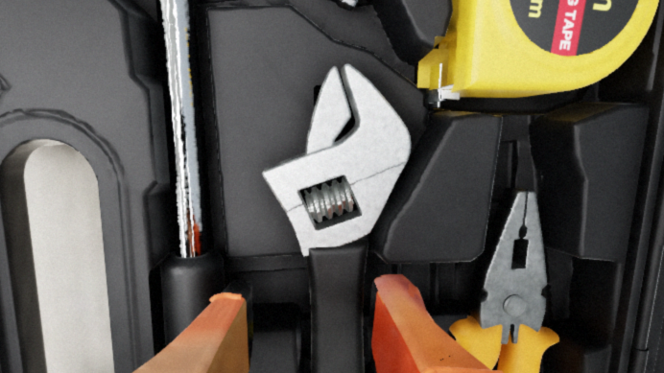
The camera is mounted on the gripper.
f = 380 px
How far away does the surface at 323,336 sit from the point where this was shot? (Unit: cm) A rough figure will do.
12 cm.
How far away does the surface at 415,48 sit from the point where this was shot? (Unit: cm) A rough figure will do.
11 cm.
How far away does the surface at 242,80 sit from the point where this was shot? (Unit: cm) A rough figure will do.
12 cm.
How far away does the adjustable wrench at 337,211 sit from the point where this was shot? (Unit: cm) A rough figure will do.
12 cm.
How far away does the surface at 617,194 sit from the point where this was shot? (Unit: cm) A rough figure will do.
12 cm.
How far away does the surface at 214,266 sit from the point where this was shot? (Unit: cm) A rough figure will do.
12 cm.
